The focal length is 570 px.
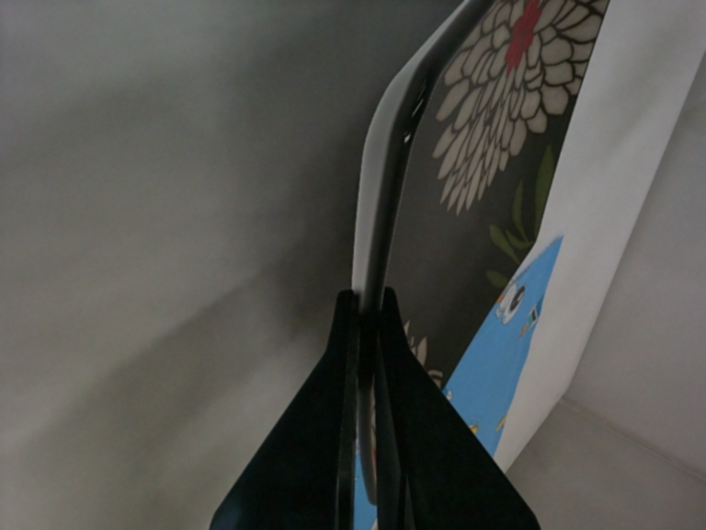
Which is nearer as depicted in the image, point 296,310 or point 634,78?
point 296,310

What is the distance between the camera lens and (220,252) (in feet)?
0.547

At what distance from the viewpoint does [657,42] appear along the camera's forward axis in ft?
1.394

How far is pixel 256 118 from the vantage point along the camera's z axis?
0.155 metres

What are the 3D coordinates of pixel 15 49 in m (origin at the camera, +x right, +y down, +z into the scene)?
(-0.061, -0.039, 0.103)

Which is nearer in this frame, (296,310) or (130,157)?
(130,157)

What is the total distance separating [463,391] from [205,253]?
313 millimetres

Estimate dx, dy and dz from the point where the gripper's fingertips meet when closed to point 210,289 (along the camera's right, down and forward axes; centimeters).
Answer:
(-4.6, -1.0, 0.6)

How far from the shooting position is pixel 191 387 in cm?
18.4

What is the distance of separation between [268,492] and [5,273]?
0.073 meters

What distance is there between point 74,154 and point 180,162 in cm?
2.7

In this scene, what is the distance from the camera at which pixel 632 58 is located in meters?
0.394

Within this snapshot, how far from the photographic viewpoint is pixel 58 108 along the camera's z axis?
11.3 cm

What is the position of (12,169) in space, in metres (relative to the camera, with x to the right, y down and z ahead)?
(-0.067, -0.019, 0.112)

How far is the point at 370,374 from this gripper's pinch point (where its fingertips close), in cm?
1.8

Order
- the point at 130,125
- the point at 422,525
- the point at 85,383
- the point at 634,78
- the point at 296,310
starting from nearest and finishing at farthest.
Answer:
the point at 422,525 < the point at 130,125 < the point at 85,383 < the point at 296,310 < the point at 634,78

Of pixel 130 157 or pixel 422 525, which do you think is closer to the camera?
pixel 422 525

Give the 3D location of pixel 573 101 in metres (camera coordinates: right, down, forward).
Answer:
(0.106, -0.079, 0.274)

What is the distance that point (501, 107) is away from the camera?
0.232m

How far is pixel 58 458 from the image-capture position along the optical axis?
0.506 ft

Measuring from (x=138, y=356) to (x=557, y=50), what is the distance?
211 mm

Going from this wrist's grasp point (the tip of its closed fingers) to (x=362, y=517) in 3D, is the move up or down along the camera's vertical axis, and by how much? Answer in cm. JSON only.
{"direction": "down", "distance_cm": 15.0}

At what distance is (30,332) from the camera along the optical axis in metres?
0.131

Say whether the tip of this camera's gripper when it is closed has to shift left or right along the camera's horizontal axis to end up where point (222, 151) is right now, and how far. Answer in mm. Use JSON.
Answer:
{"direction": "left", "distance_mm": 38}

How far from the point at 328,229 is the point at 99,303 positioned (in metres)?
0.086

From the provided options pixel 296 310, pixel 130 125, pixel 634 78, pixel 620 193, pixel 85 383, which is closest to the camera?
pixel 130 125

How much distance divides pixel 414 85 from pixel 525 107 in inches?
7.08
